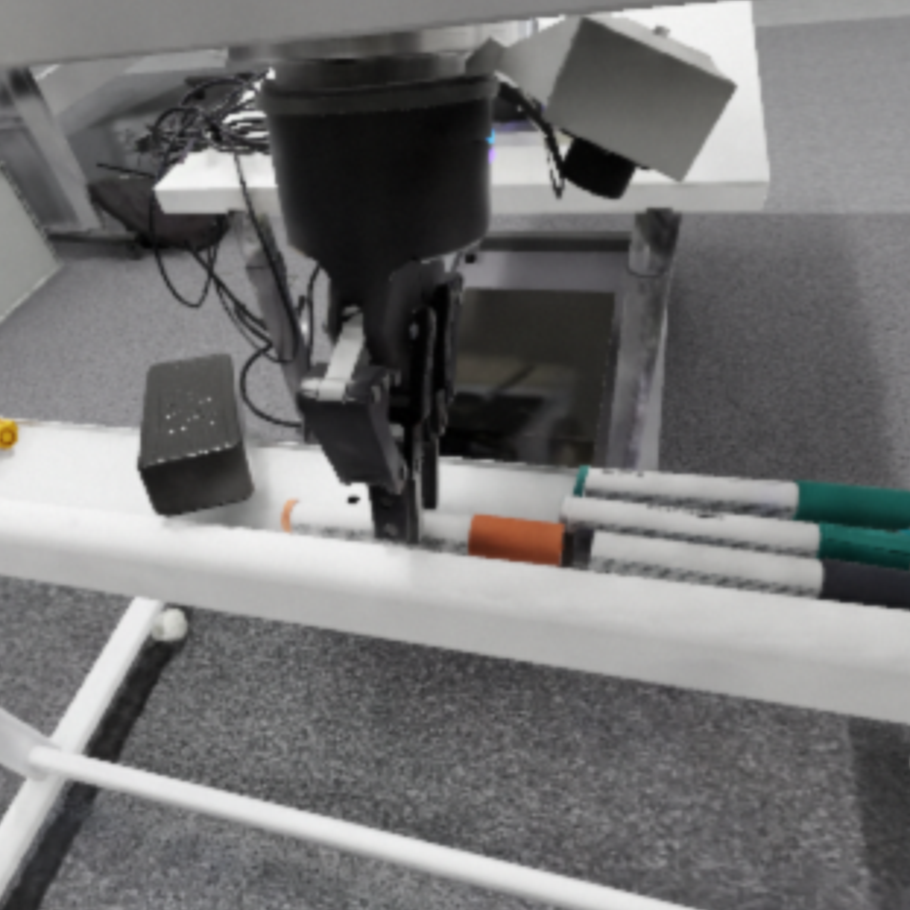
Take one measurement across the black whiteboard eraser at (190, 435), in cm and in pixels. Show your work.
Real span: about 5.1 cm
Endpoints: (140, 443), (245, 427)
Span in pixels = sqrt((245 - 140)^2 + (443 - 427)^2) = 106 px
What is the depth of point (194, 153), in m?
0.723
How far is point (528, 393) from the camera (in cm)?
132.2
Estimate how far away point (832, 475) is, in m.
1.271
